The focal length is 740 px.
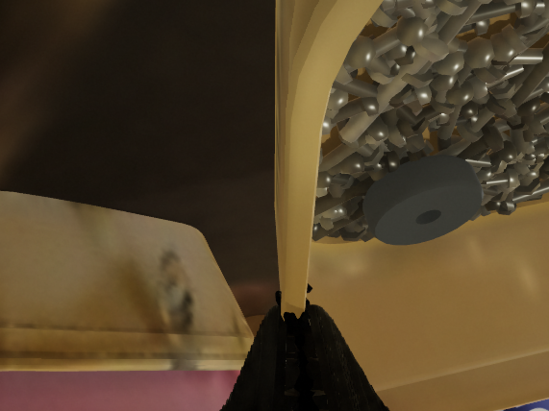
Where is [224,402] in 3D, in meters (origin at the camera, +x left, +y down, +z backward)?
(0.018, 0.070, -0.261)

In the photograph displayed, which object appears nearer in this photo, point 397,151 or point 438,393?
point 397,151

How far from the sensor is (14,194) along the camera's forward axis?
0.265 meters

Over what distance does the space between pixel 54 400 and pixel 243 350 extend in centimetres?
7.4

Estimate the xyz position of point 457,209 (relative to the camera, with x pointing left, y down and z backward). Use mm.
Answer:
(-48, 1, -193)

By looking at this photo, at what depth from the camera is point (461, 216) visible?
19.7 cm

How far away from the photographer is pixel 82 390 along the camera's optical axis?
23.8 centimetres

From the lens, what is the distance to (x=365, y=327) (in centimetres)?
21.2

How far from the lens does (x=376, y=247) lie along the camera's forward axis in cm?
22.2

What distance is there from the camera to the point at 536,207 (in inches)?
9.00

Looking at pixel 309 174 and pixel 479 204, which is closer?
pixel 309 174

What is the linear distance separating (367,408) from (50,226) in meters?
0.199

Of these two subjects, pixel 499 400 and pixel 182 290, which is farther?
pixel 182 290

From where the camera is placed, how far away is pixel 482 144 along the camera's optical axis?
18.7 cm

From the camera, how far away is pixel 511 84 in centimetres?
17.1

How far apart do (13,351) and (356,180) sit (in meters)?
0.116

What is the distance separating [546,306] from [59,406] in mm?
151
